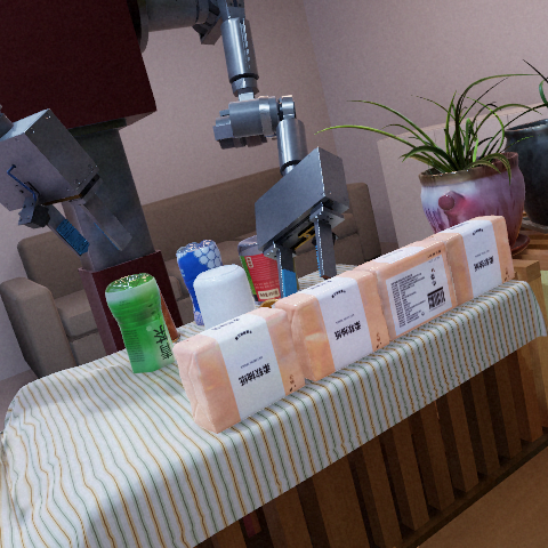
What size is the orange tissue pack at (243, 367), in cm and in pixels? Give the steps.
Physical size ≈ 11.5 cm
Edge pixels: (186, 392), (294, 346)
Size in pixels = √((294 - 186)² + (392 - 346)²) = 117 px
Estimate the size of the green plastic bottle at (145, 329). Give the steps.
Physical size ≈ 13.2 cm
Edge pixels: (125, 276), (160, 368)
Size in pixels = √((160 - 125)² + (368 - 276)²) = 98 px
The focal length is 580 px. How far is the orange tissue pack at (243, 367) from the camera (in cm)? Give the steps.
Distance from the camera = focal length × physical size / size in pixels = 580 × 11.5 / 117 = 57.0 cm
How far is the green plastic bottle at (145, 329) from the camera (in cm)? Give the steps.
Distance from the camera = focal length × physical size / size in pixels = 580 × 13.2 / 98 = 78.1 cm
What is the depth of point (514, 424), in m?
0.872
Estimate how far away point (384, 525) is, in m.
0.745
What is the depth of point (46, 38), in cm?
95.8
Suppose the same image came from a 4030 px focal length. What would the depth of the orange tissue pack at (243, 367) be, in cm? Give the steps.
Distance from the camera = focal length × physical size / size in pixels = 4030 × 11.5 / 117 = 396.1 cm
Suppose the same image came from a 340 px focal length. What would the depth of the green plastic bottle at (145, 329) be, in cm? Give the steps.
Distance from the camera = focal length × physical size / size in pixels = 340 × 13.2 / 98 = 45.8 cm
